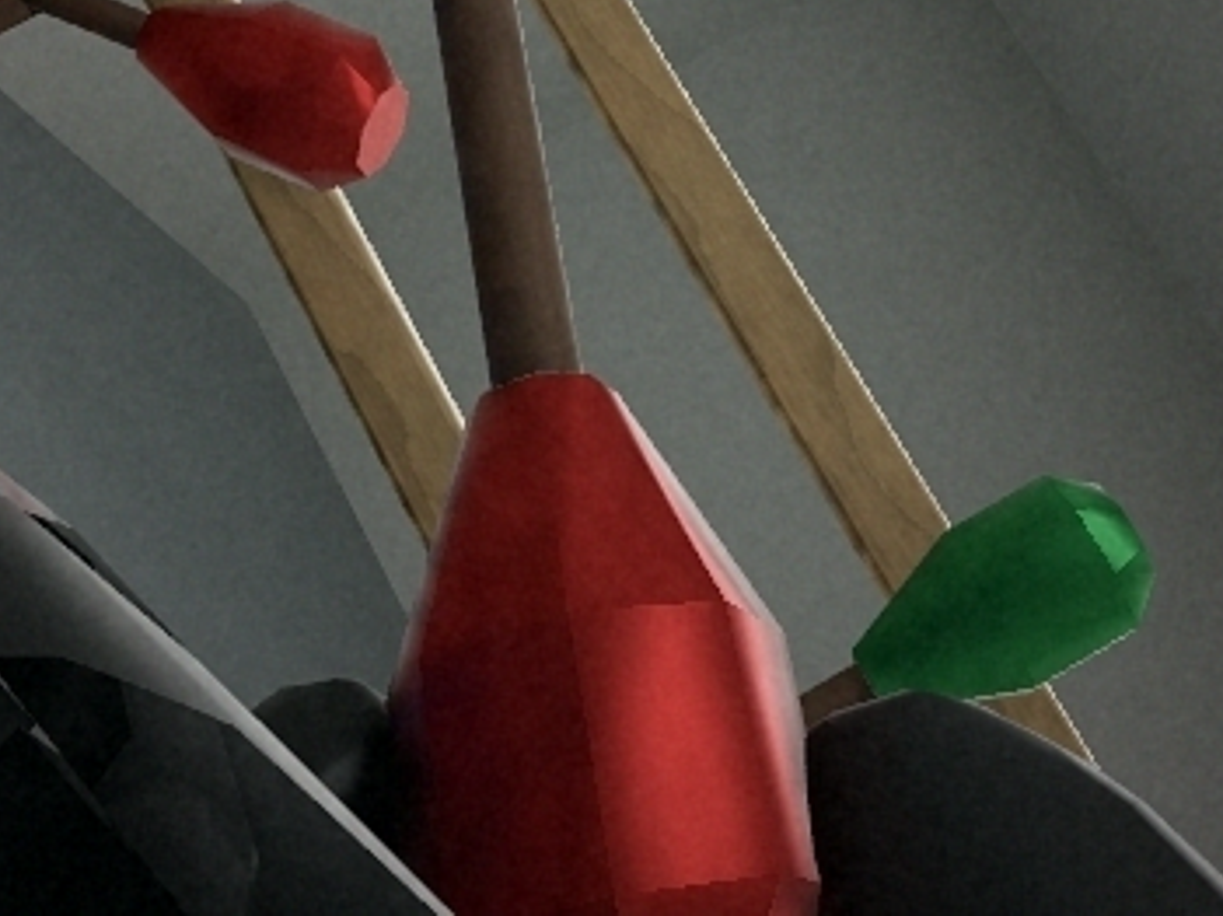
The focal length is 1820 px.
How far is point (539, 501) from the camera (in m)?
0.07
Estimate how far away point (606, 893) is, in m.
0.06
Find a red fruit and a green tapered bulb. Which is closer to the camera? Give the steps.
Red fruit: at (676, 767), depth ≈ 6.4 cm
Green tapered bulb: at (1029, 627), depth ≈ 15.0 cm
Comparison: 6.4 < 15.0
Closer: red fruit
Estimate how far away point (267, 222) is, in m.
0.21
